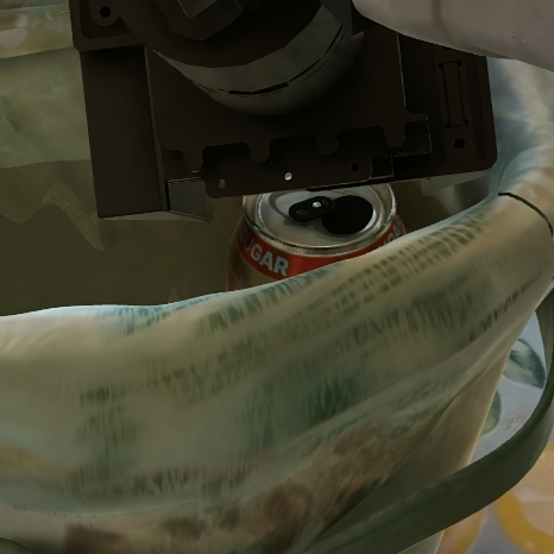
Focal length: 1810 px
The distance between the camera and the spot at (411, 423) comes out to 55.4 cm.
The spot at (422, 252) and the spot at (220, 301) are 6.3 cm apart.
The distance of the spot at (411, 423) from the spot at (157, 131) is about 11.8 cm.
The spot at (32, 121) appears at a camera distance of 65.2 cm.
Of the spot at (220, 301) and the spot at (243, 247), the one nearer the lens is the spot at (220, 301).
In the real scene, the spot at (243, 247) and the spot at (485, 304) are separated by 11.5 cm, point to point.
In camera coordinates, the spot at (422, 252) has a depth of 52.8 cm.
The distance between the lens and the spot at (485, 304) is 54.1 cm.
